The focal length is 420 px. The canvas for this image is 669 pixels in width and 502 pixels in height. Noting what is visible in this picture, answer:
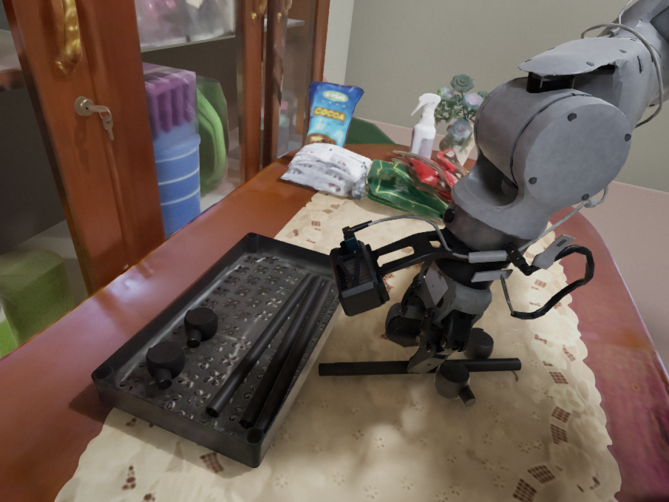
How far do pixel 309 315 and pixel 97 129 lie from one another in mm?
317

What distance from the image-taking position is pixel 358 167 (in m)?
0.779

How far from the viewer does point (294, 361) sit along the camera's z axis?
430 millimetres

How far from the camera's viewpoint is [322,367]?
0.434 meters

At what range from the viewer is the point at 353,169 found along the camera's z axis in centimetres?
77.2

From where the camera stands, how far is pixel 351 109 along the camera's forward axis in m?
0.838

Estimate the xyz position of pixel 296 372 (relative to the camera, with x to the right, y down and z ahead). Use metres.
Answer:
(-0.039, 0.125, 0.435)

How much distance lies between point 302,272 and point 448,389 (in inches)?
9.73

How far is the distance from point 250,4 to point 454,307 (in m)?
0.637

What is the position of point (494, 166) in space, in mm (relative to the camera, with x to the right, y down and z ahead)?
(143, -75, 372)

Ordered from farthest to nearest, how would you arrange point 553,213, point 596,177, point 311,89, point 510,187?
1. point 311,89
2. point 510,187
3. point 553,213
4. point 596,177

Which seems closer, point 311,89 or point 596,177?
point 596,177

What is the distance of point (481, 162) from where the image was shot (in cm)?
37.0

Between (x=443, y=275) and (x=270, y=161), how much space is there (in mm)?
636

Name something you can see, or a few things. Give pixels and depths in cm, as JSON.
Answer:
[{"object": "white packet", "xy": [350, 175], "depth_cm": 77.0}, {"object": "black rod", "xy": [337, 369], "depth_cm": 43.5}]

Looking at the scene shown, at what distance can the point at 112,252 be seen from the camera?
54.2 centimetres

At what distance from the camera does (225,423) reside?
1.246ft
